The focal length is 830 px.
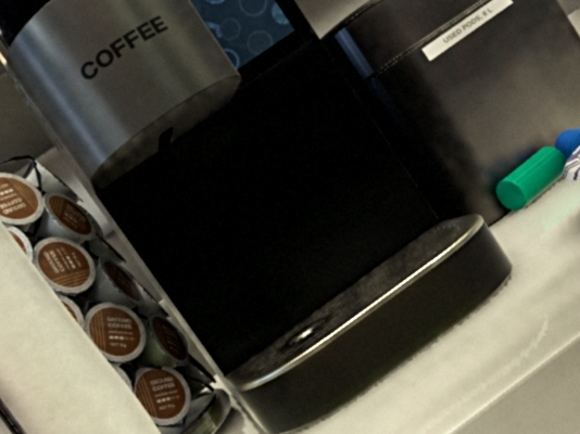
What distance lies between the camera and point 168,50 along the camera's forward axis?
1.643ft

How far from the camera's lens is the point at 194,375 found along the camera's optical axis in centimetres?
67.0

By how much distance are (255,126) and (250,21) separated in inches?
3.00

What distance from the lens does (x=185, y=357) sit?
65.5cm

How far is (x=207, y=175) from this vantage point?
614 mm

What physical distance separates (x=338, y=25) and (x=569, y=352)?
43.0 cm

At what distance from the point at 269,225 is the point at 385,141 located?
4.25 inches

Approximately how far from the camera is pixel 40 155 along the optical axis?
3.061 ft

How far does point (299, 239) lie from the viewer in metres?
0.622

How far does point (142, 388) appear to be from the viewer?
2.035ft

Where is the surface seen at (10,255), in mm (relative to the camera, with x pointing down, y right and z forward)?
(18, -130, 377)

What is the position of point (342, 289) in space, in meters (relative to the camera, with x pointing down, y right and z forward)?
(0.055, 0.039, 0.625)

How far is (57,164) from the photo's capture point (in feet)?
3.063
